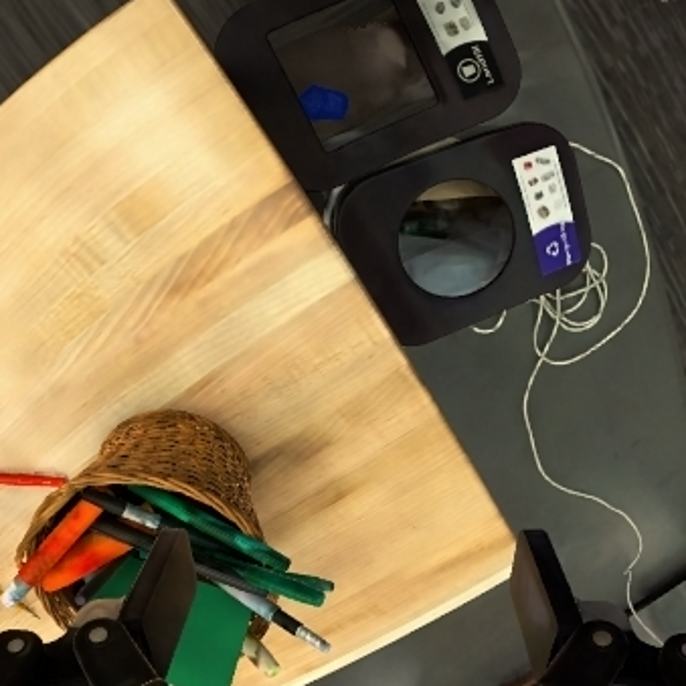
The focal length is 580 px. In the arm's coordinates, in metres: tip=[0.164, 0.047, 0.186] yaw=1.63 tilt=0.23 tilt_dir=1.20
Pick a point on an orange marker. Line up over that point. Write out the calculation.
Orange marker: pixel (47, 549)
Going straight down, the gripper lands at: (285, 272)
Error right in the picture: about -0.156 m
Error up in the picture: about -0.100 m
Picture right, in the arm's axes = (cos(yaw), sin(yaw)) = (cos(1.63), sin(1.63)) = (-0.059, 0.998)
Picture up, in the arm's axes = (-sin(yaw), cos(yaw)) = (-0.998, -0.059)
Move = error right * picture right + error up * picture up = -0.156 * (-0.059, 0.998) + (-0.100) * (-0.998, -0.059) = (0.109, -0.150) m
Goal = tip + move = (0.164, 0.047) + (0.109, -0.150) = (0.273, -0.103) m
Length of the move = sqrt(0.109^2 + (-0.150)^2) = 0.185 m
Lined up before moving (within 0.02 m)? 0.185 >= 0.02, so no
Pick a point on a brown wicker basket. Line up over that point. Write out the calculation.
Brown wicker basket: pixel (197, 464)
Going straight down, the gripper lands at: (285, 272)
Error right in the picture: about -0.068 m
Error up in the picture: about -0.092 m
Picture right, in the arm's axes = (cos(yaw), sin(yaw)) = (cos(1.63), sin(1.63)) = (-0.059, 0.998)
Picture up, in the arm's axes = (-sin(yaw), cos(yaw)) = (-0.998, -0.059)
Move = error right * picture right + error up * picture up = -0.068 * (-0.059, 0.998) + (-0.092) * (-0.998, -0.059) = (0.096, -0.062) m
Goal = tip + move = (0.164, 0.047) + (0.096, -0.062) = (0.260, -0.015) m
Length of the move = sqrt(0.096^2 + (-0.062)^2) = 0.114 m
Lined up before moving (within 0.02 m)? 0.114 >= 0.02, so no
